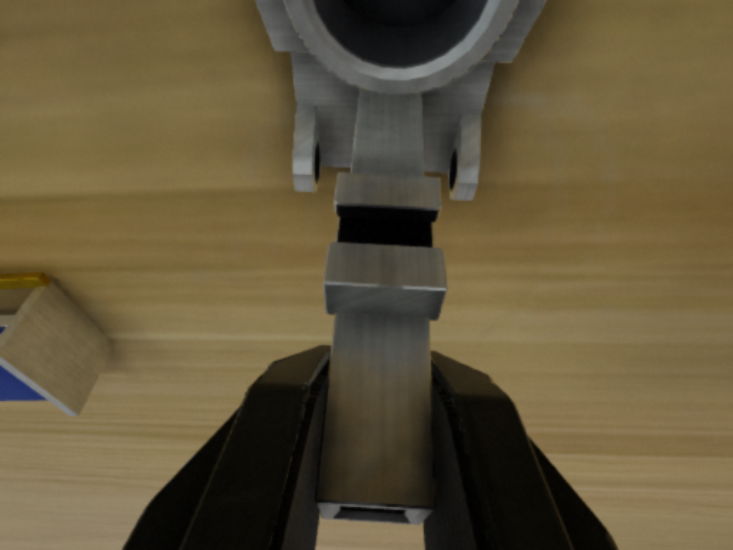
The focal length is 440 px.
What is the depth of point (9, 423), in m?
0.314
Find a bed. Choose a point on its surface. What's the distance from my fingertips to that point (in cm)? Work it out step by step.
Where the fingertips would meet: at (377, 357), depth ≈ 8.6 cm
Bed: at (59, 340), depth ≈ 19.5 cm
Forward = object depth - fingertip depth = 19.5 - 8.6 = 10.9 cm
Right of the fingertips ≈ -13.7 cm
Down from the fingertips ≈ 1.3 cm
Straight-line distance = √(forward² + right² + down²) = √(10.9² + (-13.7)² + 1.3²) = 17.6 cm
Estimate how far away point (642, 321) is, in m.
0.193
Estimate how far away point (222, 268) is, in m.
0.182
